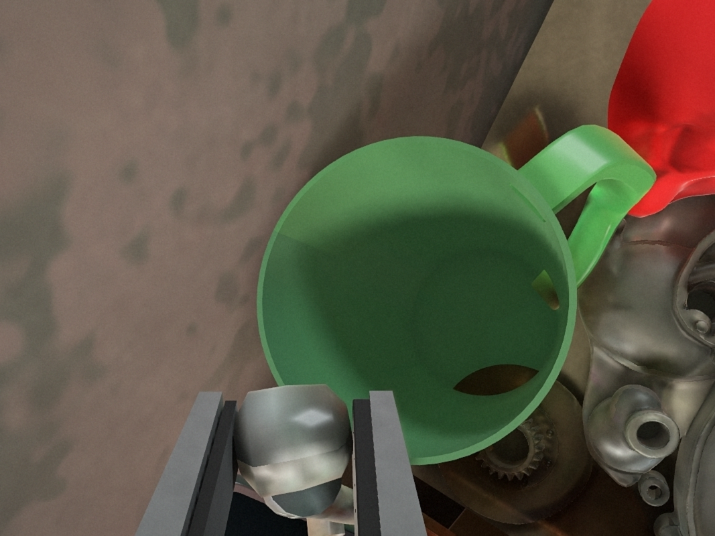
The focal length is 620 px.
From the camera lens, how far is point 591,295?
0.357 m

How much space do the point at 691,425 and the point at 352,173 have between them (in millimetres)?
238

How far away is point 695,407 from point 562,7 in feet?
0.869

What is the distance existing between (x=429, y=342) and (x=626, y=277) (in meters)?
0.130

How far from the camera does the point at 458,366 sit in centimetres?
40.9

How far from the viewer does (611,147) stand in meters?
0.235

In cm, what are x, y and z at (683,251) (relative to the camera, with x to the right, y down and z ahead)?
(17.8, -0.9, 34.7)

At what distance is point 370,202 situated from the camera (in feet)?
0.975

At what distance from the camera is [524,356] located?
0.396 meters

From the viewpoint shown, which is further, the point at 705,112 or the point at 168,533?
the point at 705,112

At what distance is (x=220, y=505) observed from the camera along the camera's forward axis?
93 millimetres

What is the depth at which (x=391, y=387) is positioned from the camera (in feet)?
1.125

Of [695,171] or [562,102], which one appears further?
[562,102]

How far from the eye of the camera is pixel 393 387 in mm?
344

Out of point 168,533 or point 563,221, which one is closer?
point 168,533

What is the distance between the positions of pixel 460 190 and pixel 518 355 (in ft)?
0.471

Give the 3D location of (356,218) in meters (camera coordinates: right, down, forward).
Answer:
(0.000, -0.024, 0.303)

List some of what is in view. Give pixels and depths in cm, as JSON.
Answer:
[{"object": "green plastic container", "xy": [485, 270], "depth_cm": 41.1}]
